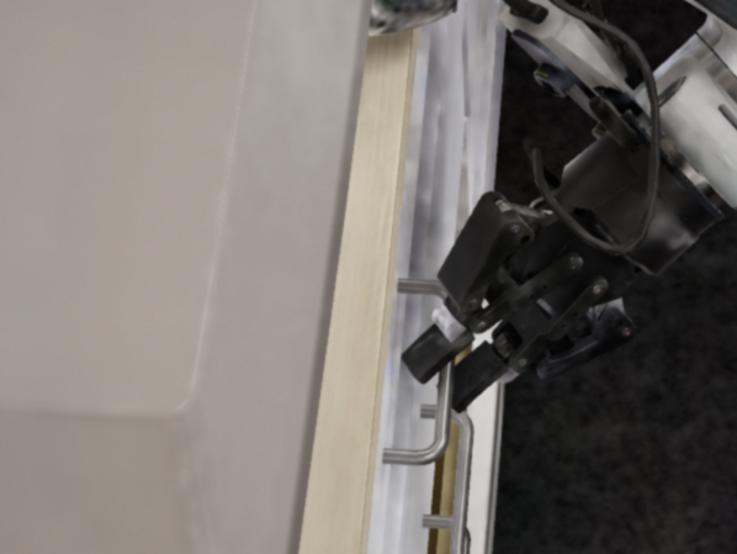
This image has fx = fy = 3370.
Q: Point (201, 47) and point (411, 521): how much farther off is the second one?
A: 0.90 m
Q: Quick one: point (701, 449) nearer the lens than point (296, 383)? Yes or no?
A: no
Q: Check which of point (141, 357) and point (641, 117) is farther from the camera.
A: point (641, 117)
